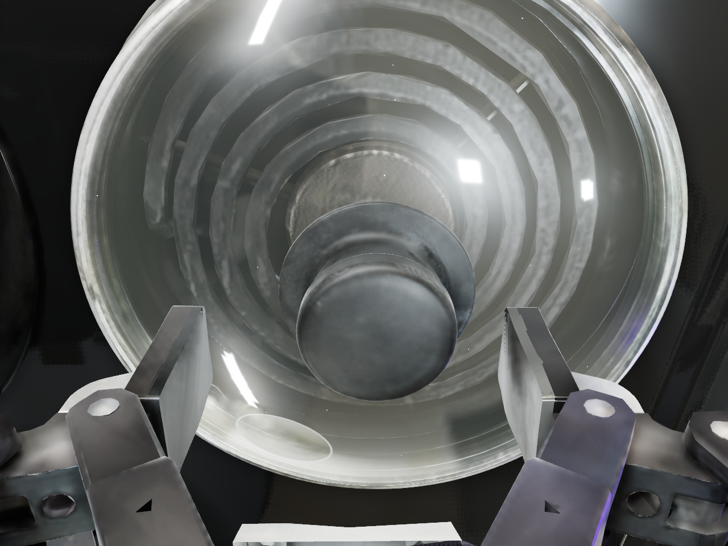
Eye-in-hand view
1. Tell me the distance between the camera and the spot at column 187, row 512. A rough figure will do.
8 centimetres, roughly.
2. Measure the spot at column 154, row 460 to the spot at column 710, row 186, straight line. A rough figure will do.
Around 20 centimetres.
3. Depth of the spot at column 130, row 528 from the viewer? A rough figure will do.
8 centimetres.
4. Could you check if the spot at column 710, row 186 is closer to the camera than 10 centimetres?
Nope
